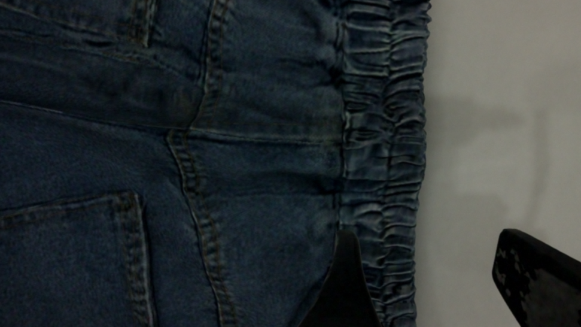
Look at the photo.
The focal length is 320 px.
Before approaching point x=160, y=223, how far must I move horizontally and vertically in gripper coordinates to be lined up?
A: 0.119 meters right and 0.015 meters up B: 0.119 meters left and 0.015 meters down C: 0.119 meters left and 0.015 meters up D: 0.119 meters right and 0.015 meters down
B
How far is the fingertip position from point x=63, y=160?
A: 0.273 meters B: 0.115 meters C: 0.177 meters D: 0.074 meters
C
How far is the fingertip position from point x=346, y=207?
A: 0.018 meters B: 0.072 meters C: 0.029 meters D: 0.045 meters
D
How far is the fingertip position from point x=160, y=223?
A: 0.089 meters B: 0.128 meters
B
